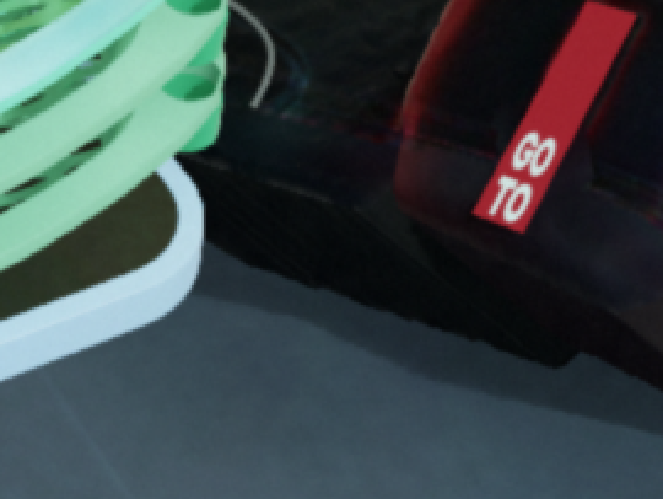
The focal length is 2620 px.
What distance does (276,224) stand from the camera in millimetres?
1830

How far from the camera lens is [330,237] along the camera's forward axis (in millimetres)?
1801

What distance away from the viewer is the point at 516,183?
5.467 ft

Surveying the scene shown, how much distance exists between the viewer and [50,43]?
1.032 m

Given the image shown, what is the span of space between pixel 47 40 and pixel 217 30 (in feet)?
0.329

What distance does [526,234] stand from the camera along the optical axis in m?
1.669

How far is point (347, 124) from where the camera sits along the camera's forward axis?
1.690 m

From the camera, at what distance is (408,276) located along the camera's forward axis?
185.6 centimetres

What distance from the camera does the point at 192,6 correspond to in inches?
44.59

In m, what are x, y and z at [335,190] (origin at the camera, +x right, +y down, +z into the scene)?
(0.002, -0.037, 1.651)

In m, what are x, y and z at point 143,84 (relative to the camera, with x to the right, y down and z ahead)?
(-0.078, -0.068, 1.078)

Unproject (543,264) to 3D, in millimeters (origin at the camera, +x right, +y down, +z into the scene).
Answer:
(135, 9, 1672)

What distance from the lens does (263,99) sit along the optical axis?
170.0 cm

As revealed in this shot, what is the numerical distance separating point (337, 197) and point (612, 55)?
207 mm
